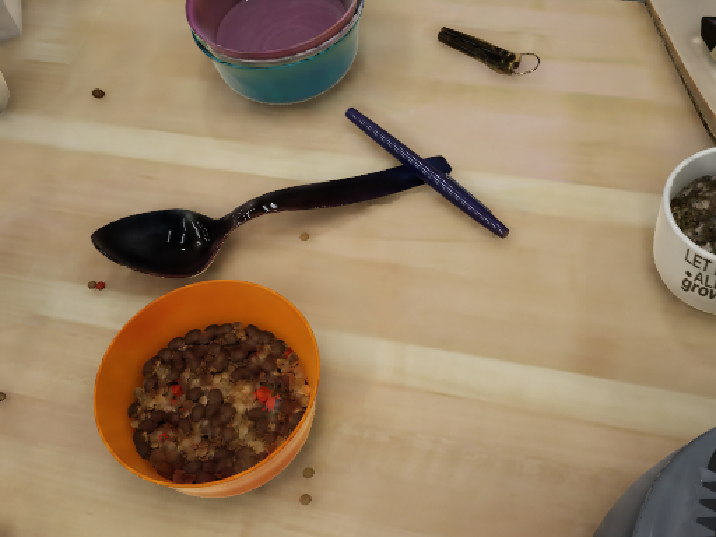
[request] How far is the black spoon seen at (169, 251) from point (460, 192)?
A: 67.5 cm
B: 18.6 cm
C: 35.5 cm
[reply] B: 18.6 cm
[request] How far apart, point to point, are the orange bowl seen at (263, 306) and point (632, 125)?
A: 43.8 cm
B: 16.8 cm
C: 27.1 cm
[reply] C: 27.1 cm
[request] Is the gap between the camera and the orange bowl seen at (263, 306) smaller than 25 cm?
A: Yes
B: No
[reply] B: No
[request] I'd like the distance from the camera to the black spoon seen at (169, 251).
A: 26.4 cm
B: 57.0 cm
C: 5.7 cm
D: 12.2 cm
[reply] B: 57.0 cm
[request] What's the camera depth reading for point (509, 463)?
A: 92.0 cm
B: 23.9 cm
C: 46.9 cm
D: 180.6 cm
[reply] C: 46.9 cm
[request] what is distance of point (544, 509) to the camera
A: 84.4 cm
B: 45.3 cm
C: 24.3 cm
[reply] B: 45.3 cm
